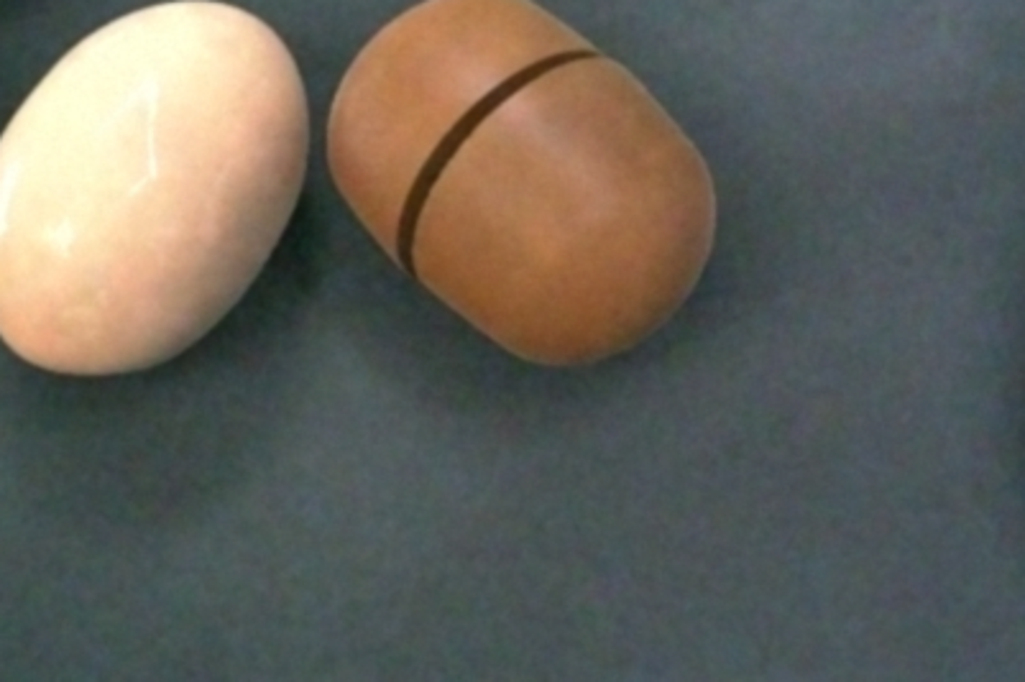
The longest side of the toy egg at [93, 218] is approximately 2.4 inches.
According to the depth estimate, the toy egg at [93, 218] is 11.8 inches from the camera.
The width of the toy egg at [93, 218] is 1.6 inches.
